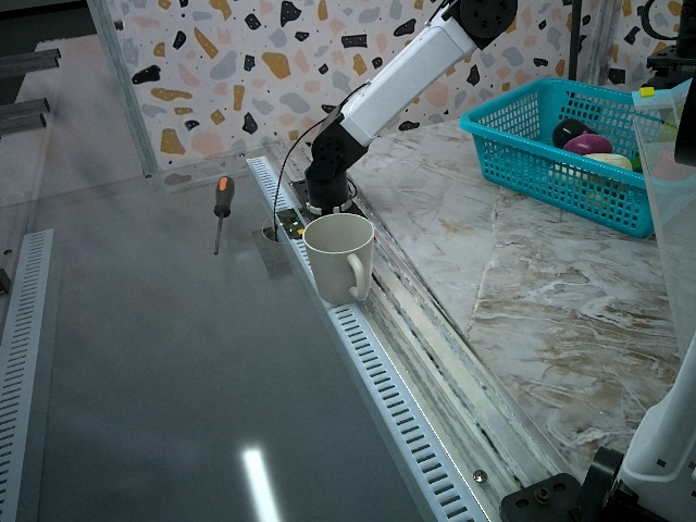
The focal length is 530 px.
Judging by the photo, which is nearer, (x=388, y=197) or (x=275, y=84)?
(x=388, y=197)

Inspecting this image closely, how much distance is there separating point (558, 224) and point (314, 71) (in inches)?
21.69

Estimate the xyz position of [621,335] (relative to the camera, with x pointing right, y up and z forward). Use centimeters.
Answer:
(30.2, -8.2, 59.0)

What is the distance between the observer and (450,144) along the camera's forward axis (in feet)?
3.329

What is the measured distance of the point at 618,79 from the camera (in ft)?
4.000

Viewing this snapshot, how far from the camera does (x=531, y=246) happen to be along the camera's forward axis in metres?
0.735

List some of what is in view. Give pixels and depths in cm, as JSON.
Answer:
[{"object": "teal plastic basket", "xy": [644, 228], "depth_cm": 70.9}, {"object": "grey mug", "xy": [345, 275], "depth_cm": 62.6}, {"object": "dark grey microphone stand", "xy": [572, 67], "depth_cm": 100.2}]

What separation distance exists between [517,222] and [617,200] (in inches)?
5.29

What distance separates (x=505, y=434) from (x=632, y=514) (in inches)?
8.47

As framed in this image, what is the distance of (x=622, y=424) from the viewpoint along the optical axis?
50.0 centimetres

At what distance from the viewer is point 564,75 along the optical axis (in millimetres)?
1243

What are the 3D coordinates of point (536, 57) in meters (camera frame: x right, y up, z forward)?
(0.421, 0.455, 1.191)

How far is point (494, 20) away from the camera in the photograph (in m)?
0.604

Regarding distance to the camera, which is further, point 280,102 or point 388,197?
point 280,102

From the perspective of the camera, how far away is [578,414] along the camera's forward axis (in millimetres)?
512

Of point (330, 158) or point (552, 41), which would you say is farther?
point (552, 41)

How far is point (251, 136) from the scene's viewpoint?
1054mm

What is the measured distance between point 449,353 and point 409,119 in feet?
2.314
